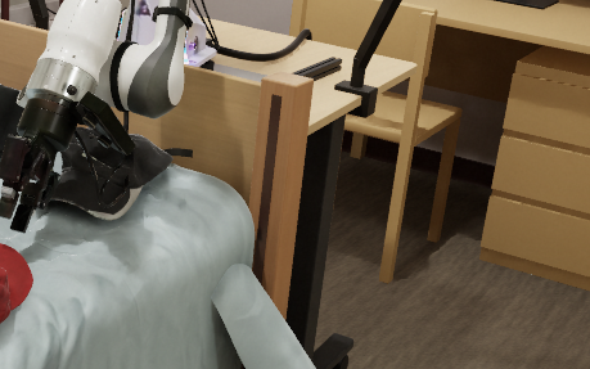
### Need depth of point x=172, y=331 from the camera. I need it in meters. Tell me briefly.
1.71 m, roughly.

### How far apart are point x=26, y=345 and point x=345, y=111 in real space, point to point? I need it in meters. Tell me briefly.
~1.09 m

### Camera-wise, point x=26, y=345 or point x=487, y=360, which is closer? Tell me briefly.
Point x=26, y=345 is the nearer one.

### Point x=345, y=111 further away than point x=321, y=301?
No

### which one closer to camera, point x=310, y=48 or point x=88, y=201? Tell me briefly.
The nearer one is point x=88, y=201.

